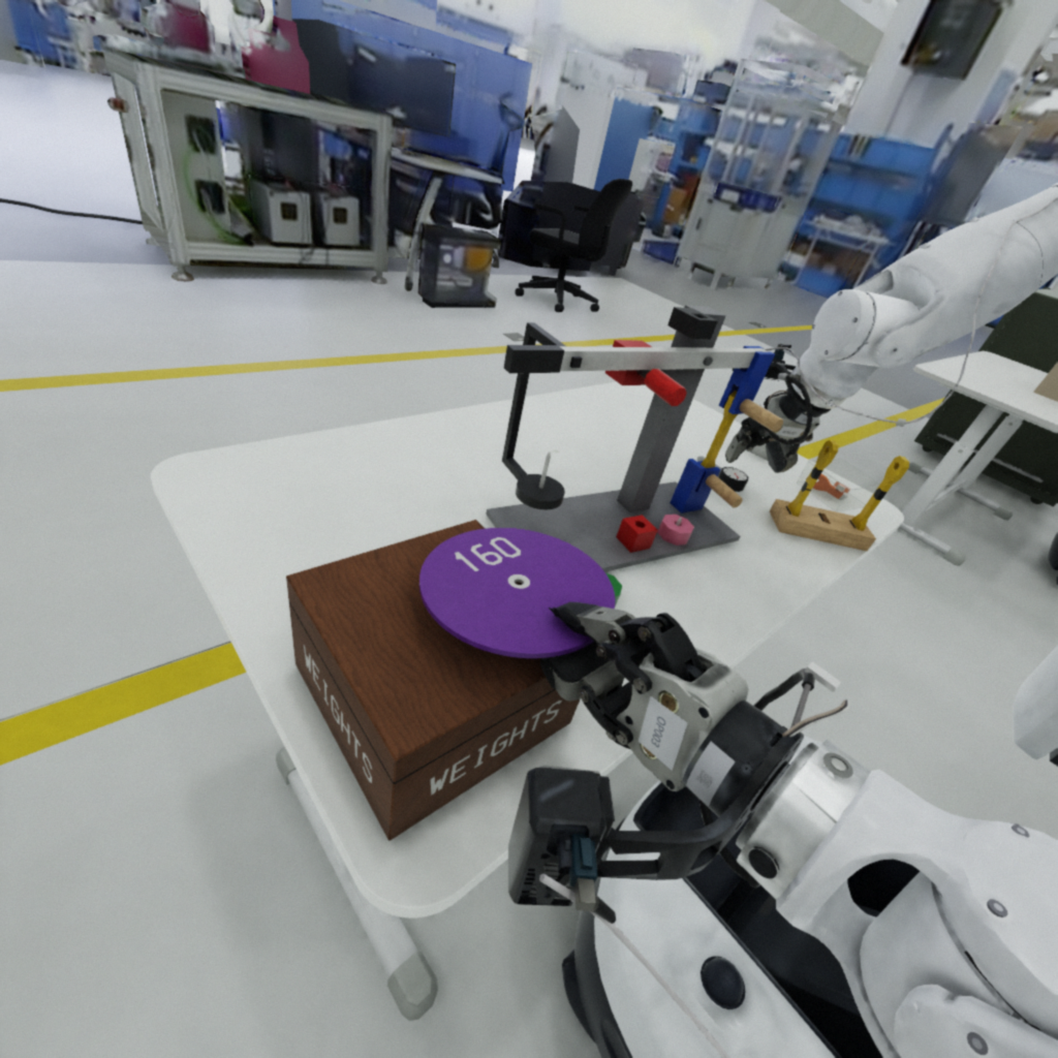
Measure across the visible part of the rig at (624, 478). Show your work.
Actual size ≈ 25.8 cm
Opposite edges: (613, 570), (641, 341)
Apparent size = √((641 − 613)² + (570 − 341)²) = 231 px
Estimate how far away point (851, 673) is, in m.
1.571
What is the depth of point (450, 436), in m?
0.828
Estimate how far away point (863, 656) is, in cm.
163.8
